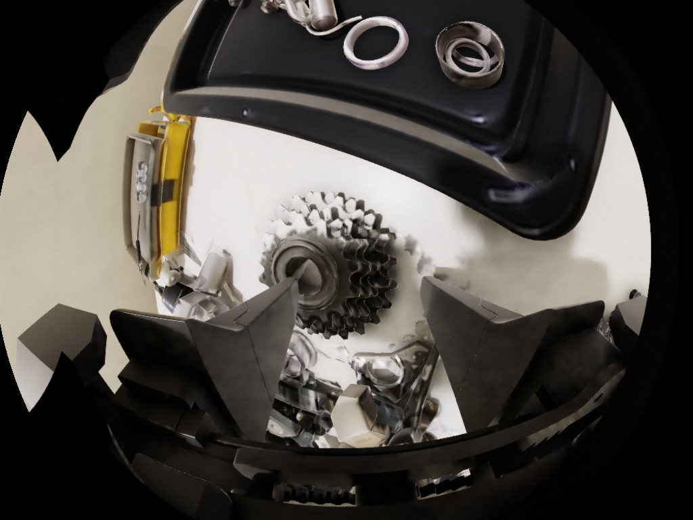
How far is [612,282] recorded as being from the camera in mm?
81

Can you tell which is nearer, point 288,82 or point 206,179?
point 288,82

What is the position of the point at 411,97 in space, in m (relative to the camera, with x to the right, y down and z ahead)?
(0.033, -0.082, 0.101)

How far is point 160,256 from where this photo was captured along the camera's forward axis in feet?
0.66

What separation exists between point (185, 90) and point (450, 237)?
0.24 m

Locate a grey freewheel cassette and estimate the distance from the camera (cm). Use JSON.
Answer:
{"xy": [295, 243], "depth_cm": 12.0}

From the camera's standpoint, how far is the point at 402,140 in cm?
8.6

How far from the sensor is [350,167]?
13.1cm

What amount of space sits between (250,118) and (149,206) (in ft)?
0.46

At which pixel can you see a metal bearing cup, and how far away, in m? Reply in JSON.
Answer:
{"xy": [470, 29], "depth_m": 0.067}

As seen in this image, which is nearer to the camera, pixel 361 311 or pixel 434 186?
pixel 434 186

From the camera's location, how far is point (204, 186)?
186 millimetres

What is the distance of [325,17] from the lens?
0.288 ft

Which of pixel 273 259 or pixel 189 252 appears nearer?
pixel 273 259

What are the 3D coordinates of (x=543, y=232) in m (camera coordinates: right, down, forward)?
(0.076, -0.011, 0.072)

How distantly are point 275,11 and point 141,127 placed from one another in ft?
0.64

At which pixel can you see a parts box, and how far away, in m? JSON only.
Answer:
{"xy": [155, 208], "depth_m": 0.173}

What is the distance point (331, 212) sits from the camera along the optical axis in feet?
0.42

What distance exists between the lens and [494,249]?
112 mm

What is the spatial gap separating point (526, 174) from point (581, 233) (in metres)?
0.06

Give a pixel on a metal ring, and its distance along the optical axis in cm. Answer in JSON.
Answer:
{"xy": [403, 37], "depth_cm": 8.7}
